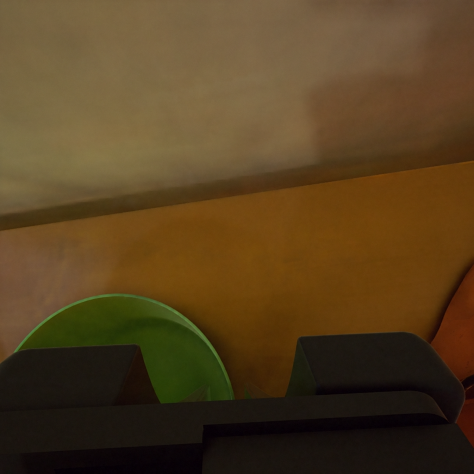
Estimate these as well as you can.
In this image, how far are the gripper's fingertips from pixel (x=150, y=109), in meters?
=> The gap from the gripper tips to pixel (x=150, y=109) is around 0.144 meters.
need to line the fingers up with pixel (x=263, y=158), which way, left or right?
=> Relative to my fingers, pixel (x=263, y=158) is on my right.
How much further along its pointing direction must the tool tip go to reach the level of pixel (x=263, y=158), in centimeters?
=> The forward distance from the fingertips along the tool axis to pixel (x=263, y=158) is 12.5 centimeters.
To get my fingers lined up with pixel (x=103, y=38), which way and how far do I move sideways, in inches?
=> In the left-right direction, pixel (x=103, y=38) is displaced from the claw by 1.8 inches left.
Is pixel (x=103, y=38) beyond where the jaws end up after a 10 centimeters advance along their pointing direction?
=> No
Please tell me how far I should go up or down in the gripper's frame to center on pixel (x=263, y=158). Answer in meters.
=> In the gripper's frame, the vertical correction needed to align with pixel (x=263, y=158) is 0.079 meters up.
